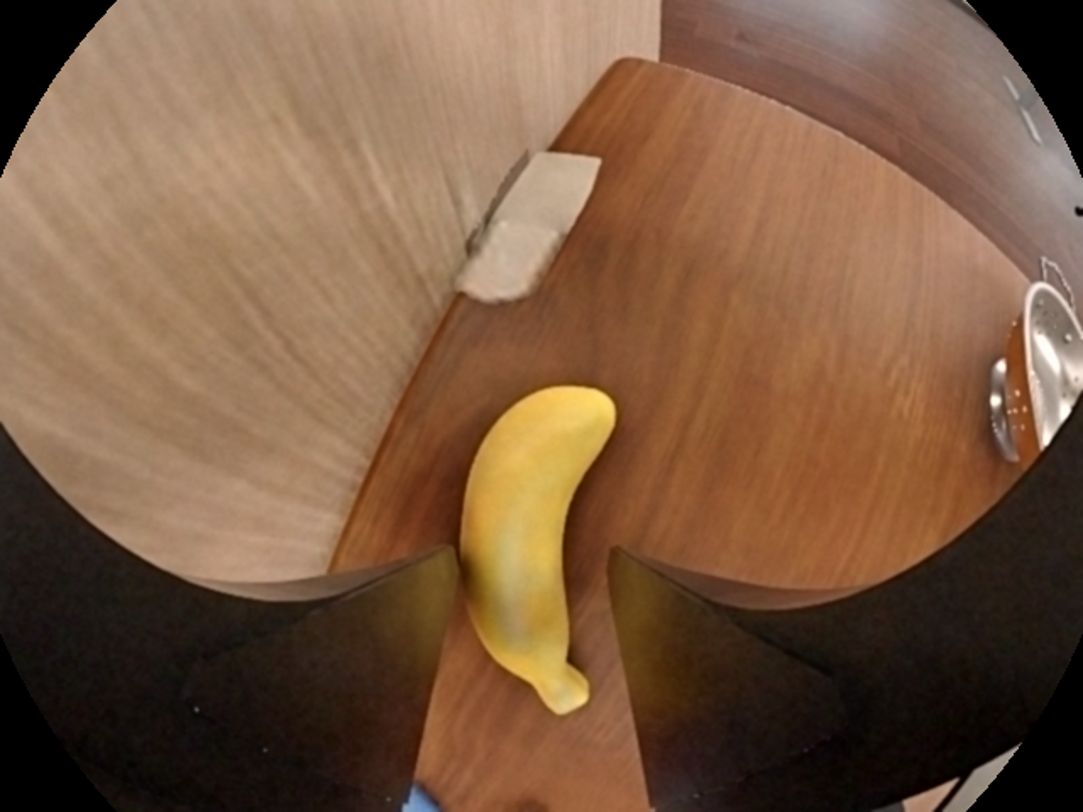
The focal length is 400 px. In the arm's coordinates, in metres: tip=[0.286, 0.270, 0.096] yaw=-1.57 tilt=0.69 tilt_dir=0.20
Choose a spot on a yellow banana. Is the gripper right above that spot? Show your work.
Yellow banana: pixel (538, 460)
Going straight down, the gripper lands at: (540, 547)
Gap right in the image ≈ 0.004 m
Gap up in the image ≈ 0.027 m
Image right, in the arm's axes = (cos(yaw), sin(yaw)) = (cos(-1.57), sin(-1.57)) = (0.001, -1.000)
Image up, in the arm's axes = (-sin(yaw), cos(yaw)) = (1.000, 0.001)
Move = gap right × image right + gap up × image up = 0.004 × (0.001, -1.000) + 0.027 × (1.000, 0.001) = (0.027, -0.004) m
Target = tip + move = (0.286, 0.270) + (0.027, -0.004) = (0.313, 0.266) m
Length of the move = √(0.027² + (-0.004)²) = 0.027 m
Lined up (within 0.02 m)? 0.027 ≥ 0.02, so no
